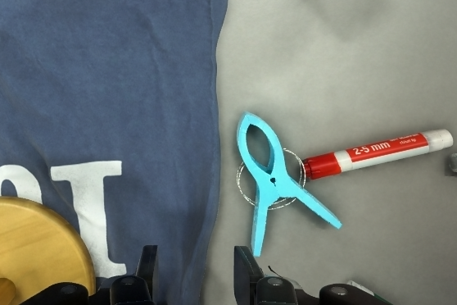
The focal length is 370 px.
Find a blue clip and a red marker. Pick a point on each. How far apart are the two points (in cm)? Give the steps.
Blue clip: at (268, 188), depth ≈ 31.1 cm
Red marker: at (391, 148), depth ≈ 30.8 cm
Difference in the image plane ≈ 10.6 cm
Depth difference = 31.1 - 30.8 = 0.3 cm
Distance = √(difference in the image plane² + depth difference²) = √(10.6² + 0.3²) = 10.6 cm
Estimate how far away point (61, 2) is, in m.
0.323
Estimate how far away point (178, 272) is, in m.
0.340
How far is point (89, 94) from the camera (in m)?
0.330
